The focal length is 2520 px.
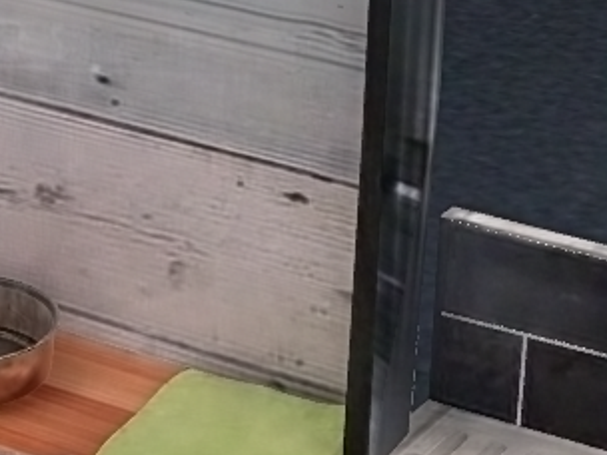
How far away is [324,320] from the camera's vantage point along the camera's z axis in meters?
1.190

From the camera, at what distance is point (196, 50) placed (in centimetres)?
117.1

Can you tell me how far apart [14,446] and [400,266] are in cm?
20.0

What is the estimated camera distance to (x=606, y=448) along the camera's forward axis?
117.9 centimetres

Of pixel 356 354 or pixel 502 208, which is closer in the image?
pixel 356 354

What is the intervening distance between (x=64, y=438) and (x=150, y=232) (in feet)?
0.374

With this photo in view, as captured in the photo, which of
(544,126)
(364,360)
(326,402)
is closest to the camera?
(364,360)

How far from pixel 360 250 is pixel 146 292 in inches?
6.67

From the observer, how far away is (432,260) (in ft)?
8.722

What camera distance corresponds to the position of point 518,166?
2.897 metres

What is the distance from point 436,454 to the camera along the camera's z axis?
1.170m

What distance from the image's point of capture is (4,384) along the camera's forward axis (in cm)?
118.8

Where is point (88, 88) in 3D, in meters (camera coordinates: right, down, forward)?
(-0.103, -0.067, 1.210)

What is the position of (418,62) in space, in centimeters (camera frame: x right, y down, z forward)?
(5.0, -7.1, 108.8)

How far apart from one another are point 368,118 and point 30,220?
24.7 centimetres

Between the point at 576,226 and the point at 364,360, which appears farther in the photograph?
the point at 576,226

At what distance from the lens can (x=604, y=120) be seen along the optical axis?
3.035 meters

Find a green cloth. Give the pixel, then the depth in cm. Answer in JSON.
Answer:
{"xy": [292, 438], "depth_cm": 116.9}
